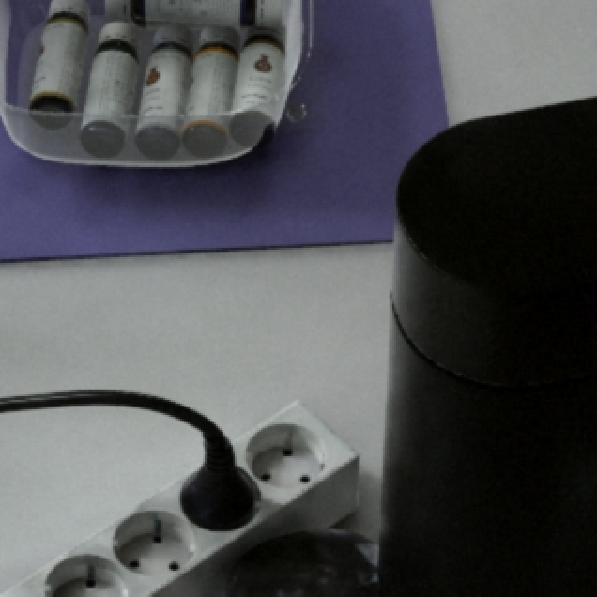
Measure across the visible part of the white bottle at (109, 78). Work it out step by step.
Real size ≈ 2.3 cm
Edge pixels: (90, 75), (135, 82)
Size in pixels = √((135 - 90)² + (82 - 75)²) = 46 px
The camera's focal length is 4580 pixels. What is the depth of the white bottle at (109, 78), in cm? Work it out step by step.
Distance from the camera = focal length · real size / size in pixels = 4580 · 2.3 / 46 = 229.0 cm
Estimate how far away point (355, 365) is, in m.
2.27
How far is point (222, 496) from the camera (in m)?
2.15
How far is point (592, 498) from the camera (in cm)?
203.3
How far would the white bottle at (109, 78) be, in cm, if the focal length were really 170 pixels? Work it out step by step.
Distance from the camera = focal length · real size / size in pixels = 170 · 2.3 / 46 = 8.5 cm
